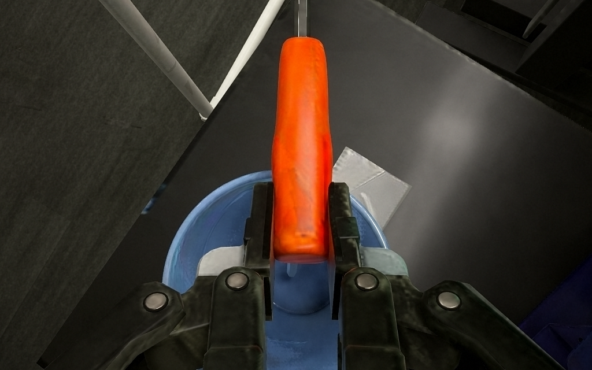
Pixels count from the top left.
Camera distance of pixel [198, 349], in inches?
5.1 inches

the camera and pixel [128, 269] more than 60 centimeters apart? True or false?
false

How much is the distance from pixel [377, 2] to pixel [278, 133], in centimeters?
22.8 centimeters

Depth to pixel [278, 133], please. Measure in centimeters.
16.5 centimeters

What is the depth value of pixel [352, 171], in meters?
0.347 meters

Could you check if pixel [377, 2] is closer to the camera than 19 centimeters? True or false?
false

